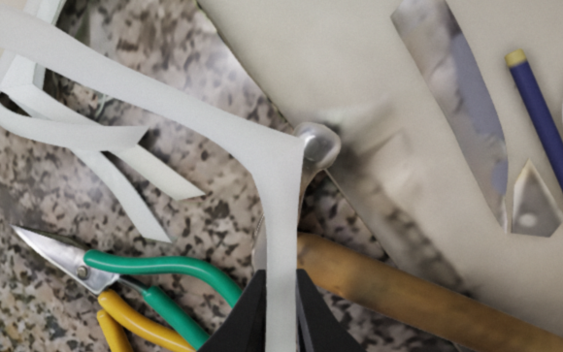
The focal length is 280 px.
The scissors at pixel (91, 276) appears at a camera distance of nineteen centimetres.
From the viewpoint of this photo, the navy pen at pixel (521, 69) is fourteen centimetres away.
Between the white angled strip at pixel (284, 154) and the hammer at pixel (383, 291), the greater distance from the camera belongs to the hammer.
Pixel (139, 195) sits nineteen centimetres from the camera.
